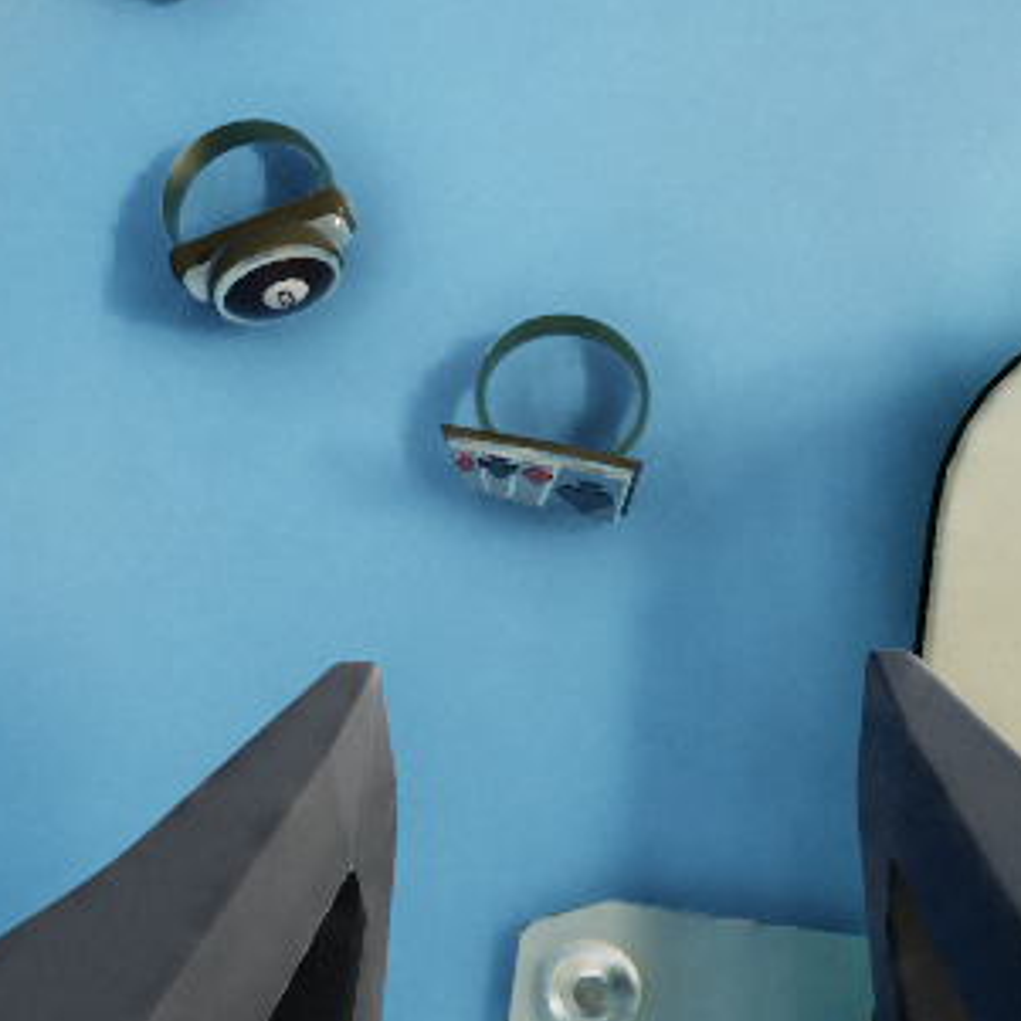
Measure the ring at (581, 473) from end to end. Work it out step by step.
Physical size: about 2.2 cm
Edges: (527, 504), (574, 316)
Size in pixels = sqrt((574 - 527)^2 + (504 - 316)^2) = 194 px
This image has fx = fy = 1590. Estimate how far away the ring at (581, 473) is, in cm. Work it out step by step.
Depth = focal length * physical size / size in pixels = 1590 * 2.2 / 194 = 18.0 cm
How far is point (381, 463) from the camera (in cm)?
18.3
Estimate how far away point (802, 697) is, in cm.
18.2
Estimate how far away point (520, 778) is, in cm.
18.3
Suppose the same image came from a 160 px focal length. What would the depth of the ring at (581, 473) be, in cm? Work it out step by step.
Depth = focal length * physical size / size in pixels = 160 * 2.2 / 194 = 1.8 cm
